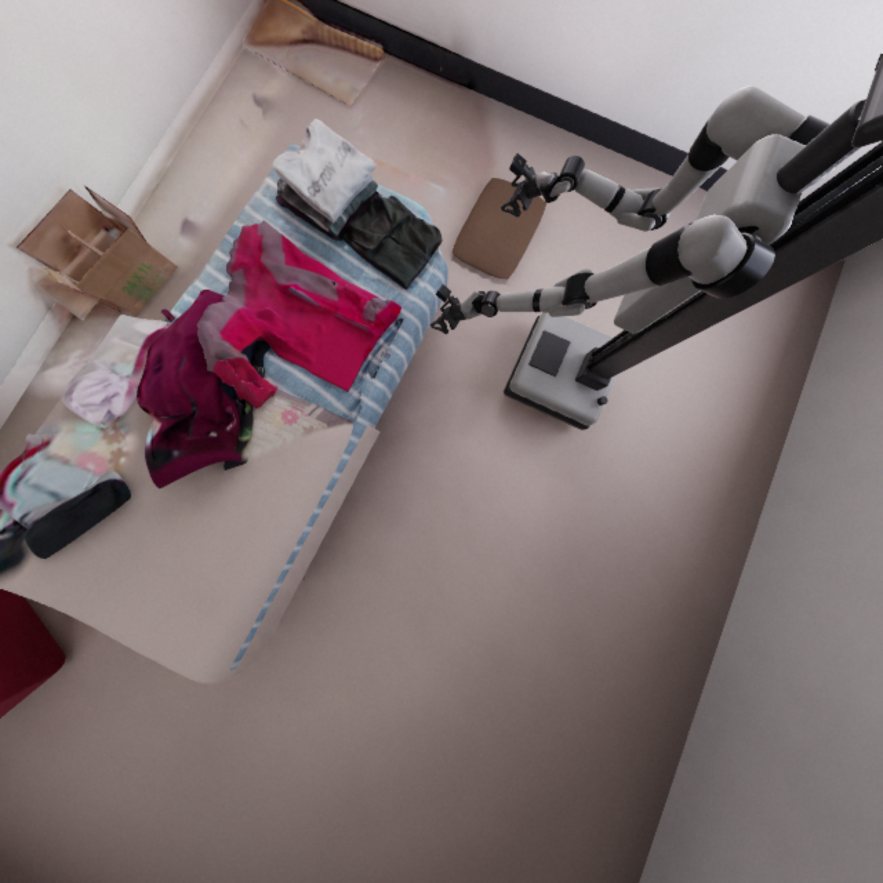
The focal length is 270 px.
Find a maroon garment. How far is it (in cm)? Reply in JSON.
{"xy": [173, 442], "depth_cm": 88.4}
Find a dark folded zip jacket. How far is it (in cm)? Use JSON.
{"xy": [410, 250], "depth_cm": 108.4}
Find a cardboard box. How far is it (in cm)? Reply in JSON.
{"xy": [133, 269], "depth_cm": 140.8}
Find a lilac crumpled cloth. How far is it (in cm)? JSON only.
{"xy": [95, 392], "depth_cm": 92.7}
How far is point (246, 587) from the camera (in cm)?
95.6
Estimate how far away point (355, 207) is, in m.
1.06
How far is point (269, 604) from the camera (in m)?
1.01
